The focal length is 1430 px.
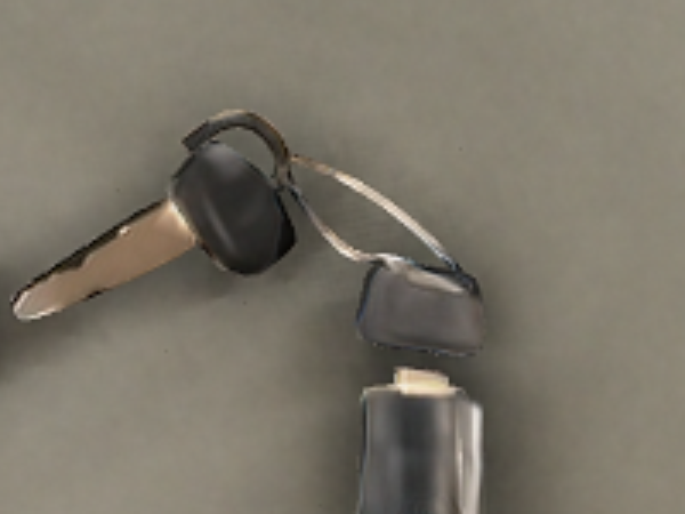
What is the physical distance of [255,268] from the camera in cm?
23.3

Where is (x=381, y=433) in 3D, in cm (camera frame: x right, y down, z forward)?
(0.6, 2.7, 22.0)

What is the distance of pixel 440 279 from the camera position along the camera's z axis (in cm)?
22.4

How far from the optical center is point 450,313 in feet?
0.749

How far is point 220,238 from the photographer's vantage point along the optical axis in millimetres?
227

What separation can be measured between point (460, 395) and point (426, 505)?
18 mm

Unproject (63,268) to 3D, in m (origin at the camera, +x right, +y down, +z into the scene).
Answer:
(-0.042, 0.002, 0.218)

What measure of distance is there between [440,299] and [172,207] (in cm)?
4.5

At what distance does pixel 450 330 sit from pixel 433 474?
0.079ft

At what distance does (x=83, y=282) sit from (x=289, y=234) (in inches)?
1.37

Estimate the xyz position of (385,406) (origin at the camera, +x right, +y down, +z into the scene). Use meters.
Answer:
(0.007, 0.023, 0.220)

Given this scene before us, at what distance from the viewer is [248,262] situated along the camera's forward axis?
231 mm

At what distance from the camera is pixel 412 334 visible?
223 millimetres

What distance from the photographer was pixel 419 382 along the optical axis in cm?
22.4

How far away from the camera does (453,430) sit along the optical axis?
0.220 m

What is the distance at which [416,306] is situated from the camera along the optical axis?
0.224 metres

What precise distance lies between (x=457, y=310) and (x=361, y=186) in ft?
0.083

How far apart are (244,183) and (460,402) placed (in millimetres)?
48
